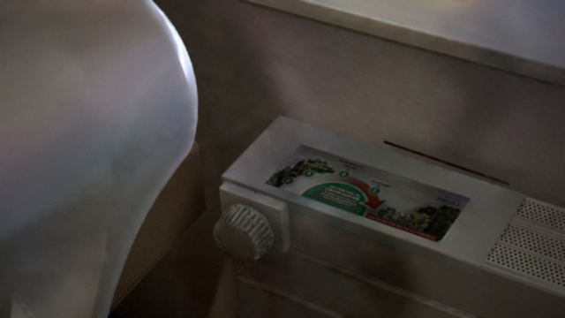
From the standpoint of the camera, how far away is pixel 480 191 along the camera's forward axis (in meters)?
1.196

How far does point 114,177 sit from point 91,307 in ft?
0.195

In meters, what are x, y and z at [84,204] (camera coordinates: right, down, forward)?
(-0.075, 0.017, 0.436)

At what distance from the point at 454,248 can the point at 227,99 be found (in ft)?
1.172

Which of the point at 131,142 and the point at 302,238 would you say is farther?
the point at 302,238

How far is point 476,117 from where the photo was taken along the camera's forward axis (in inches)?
45.91

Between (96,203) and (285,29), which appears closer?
(96,203)

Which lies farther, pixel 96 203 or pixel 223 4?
pixel 223 4

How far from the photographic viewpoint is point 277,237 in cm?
122.9

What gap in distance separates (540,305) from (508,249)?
2.56 inches

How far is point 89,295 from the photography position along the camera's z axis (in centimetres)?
46.2

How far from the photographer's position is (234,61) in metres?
1.310

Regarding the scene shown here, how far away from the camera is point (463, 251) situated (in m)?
1.128

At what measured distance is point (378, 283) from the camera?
3.967 ft

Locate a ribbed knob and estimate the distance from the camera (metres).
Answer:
[246,246], 1.211 metres

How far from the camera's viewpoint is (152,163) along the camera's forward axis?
1.503 ft

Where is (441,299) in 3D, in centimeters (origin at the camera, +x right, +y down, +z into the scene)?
(16.1, 14.2, 116.9)

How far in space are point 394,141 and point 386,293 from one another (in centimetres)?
16.4
